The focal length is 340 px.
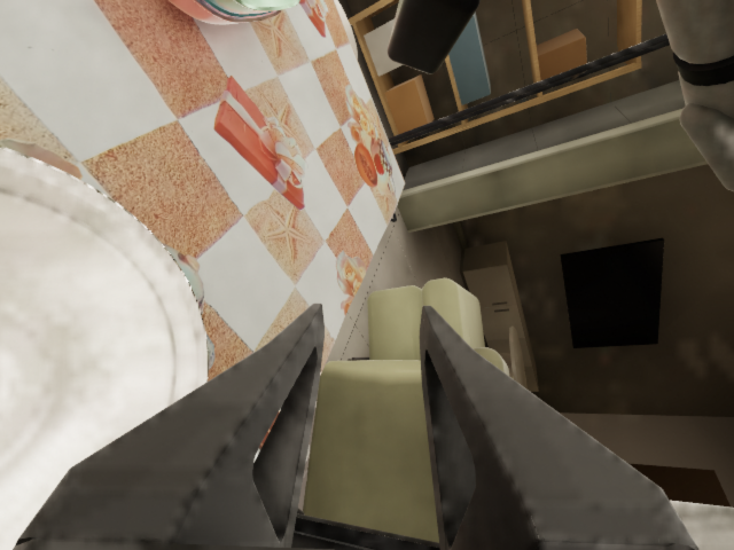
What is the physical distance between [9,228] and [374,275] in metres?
1.532

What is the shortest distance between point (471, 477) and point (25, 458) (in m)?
0.154

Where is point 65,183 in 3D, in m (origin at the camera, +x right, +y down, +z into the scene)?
(-0.096, -0.029, 0.108)

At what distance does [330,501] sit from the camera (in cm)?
87.4

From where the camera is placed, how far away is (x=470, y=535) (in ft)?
0.200

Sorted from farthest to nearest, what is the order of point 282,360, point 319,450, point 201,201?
point 319,450, point 201,201, point 282,360

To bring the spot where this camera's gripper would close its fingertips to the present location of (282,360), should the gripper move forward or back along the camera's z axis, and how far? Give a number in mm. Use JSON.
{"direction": "back", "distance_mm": 43}

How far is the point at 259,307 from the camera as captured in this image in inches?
9.25

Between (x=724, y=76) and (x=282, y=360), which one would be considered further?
(x=724, y=76)

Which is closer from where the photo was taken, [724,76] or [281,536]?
[281,536]

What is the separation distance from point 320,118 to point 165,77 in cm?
17.0

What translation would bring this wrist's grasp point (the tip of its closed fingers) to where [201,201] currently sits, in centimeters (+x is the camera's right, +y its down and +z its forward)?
(-10.3, -6.1, 9.1)

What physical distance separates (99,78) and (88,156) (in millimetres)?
42

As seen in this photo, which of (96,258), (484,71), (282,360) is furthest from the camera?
(484,71)

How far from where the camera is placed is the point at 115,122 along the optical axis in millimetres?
170

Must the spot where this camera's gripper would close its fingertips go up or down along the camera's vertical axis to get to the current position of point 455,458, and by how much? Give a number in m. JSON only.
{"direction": "down", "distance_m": 0.034}

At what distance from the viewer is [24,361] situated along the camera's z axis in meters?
0.127

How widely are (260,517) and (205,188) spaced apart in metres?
0.196

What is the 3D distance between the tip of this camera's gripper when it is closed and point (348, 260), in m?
0.230

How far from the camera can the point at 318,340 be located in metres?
0.108

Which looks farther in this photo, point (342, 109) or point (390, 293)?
point (390, 293)

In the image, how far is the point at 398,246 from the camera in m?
1.973

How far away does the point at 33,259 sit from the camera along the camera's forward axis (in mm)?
124

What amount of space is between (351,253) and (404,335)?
1047 mm

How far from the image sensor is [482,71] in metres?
1.674

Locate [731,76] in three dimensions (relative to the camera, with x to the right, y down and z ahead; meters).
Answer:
(0.277, -0.152, 0.251)

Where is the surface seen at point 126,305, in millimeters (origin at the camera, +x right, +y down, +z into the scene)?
(-97, 12, 138)
